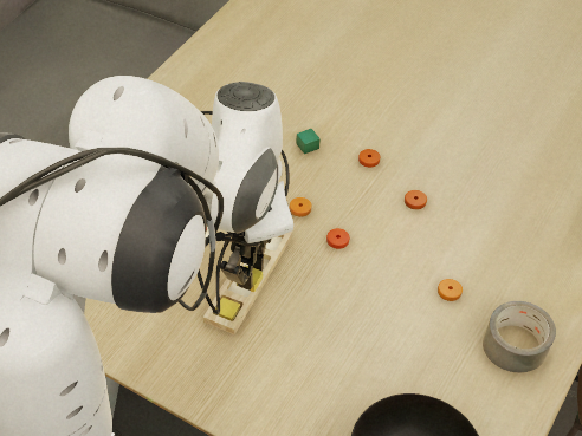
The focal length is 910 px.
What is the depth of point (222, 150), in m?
1.055
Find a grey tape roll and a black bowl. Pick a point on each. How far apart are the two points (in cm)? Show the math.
Grey tape roll: pixel (522, 310), depth: about 133.9 cm
Black bowl: pixel (399, 430), depth: about 125.4 cm
Difference across the image: about 25.5 cm
Depth difference = 133.9 - 125.4 = 8.5 cm
Distance = sqrt(difference across the image^2 + depth difference^2) = sqrt(25.5^2 + 8.5^2) = 26.9 cm
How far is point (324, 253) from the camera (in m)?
1.467
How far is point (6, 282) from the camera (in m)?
0.697
